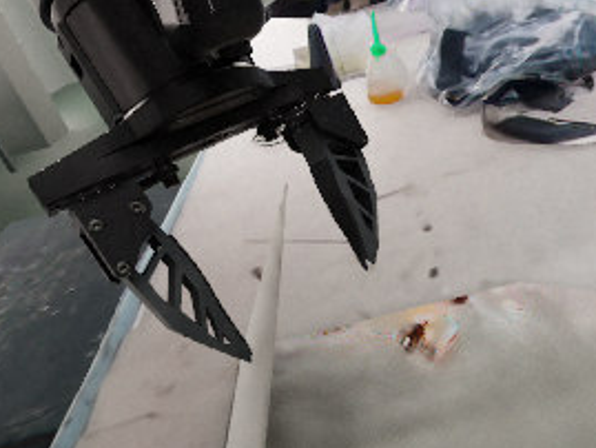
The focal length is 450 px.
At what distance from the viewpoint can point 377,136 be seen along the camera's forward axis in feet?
2.18

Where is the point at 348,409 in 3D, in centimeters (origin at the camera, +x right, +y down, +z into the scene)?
(3.5, 11.6, 28.9)

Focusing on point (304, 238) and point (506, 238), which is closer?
point (506, 238)

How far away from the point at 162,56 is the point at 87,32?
3.2 cm

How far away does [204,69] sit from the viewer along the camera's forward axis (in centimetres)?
20.1

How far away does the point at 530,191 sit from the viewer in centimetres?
43.3

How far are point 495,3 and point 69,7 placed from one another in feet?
2.79

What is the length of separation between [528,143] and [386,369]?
0.36 metres

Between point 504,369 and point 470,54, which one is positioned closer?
point 504,369

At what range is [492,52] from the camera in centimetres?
70.8

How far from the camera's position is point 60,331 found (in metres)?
0.67

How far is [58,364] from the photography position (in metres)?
0.60

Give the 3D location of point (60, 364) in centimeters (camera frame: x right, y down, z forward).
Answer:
(-26.9, 16.4, 60.2)

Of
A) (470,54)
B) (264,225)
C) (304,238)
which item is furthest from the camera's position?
(470,54)

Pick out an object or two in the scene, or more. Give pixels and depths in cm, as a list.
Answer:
- small squeeze bottle (382, 69): 75.0 cm
- black strap (515, 131): 52.4 cm
- clear plastic bag (468, 29): 76.7 cm

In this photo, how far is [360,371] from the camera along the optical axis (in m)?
0.31

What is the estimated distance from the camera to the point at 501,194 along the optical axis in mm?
445

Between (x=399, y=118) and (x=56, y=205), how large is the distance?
590mm
